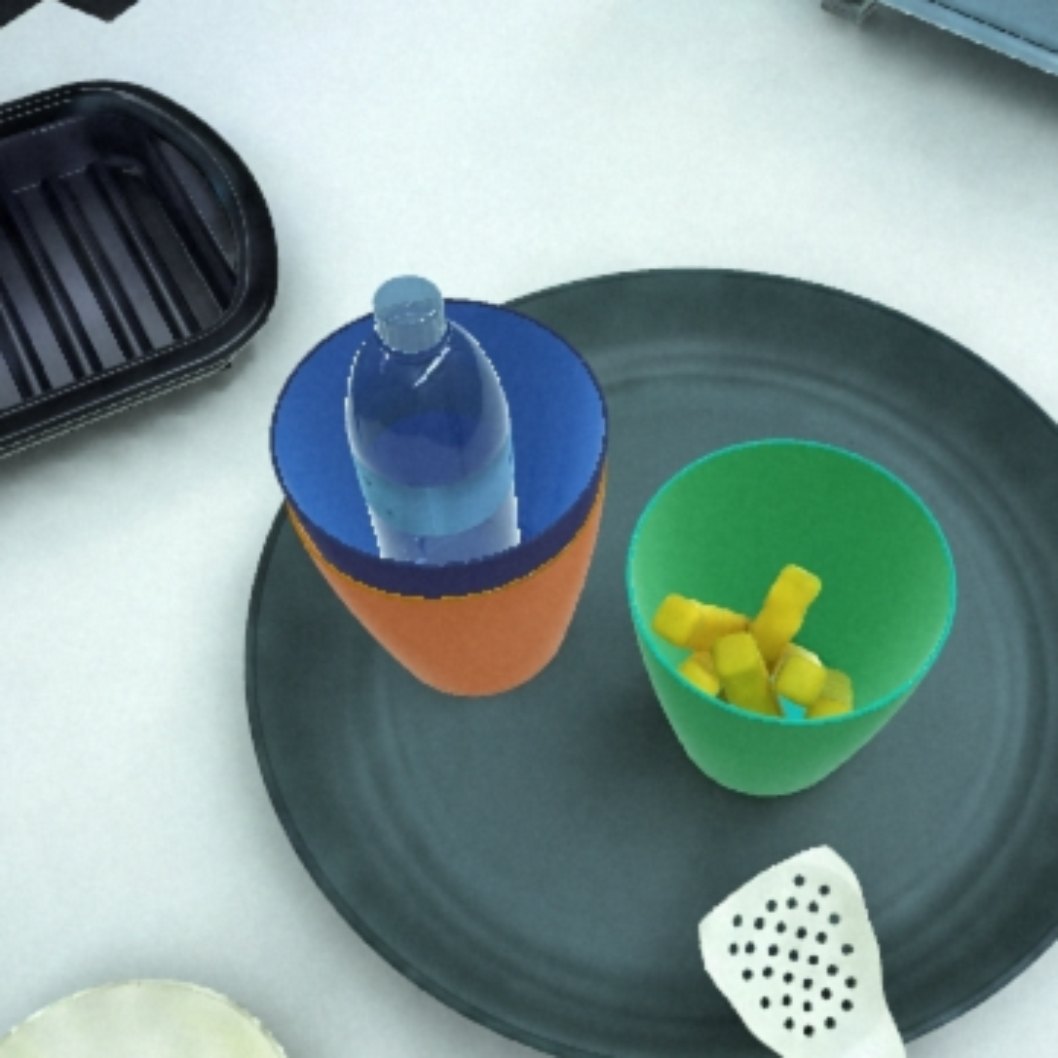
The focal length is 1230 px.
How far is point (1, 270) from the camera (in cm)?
43.8
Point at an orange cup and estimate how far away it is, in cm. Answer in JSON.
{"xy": [515, 647], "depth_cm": 31.7}
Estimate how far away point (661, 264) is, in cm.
45.9
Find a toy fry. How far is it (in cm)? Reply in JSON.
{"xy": [685, 623], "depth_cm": 30.7}
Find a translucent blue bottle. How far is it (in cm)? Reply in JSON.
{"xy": [416, 474], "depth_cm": 27.6}
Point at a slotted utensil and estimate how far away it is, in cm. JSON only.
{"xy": [875, 1050], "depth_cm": 27.5}
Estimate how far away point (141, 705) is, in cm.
35.4
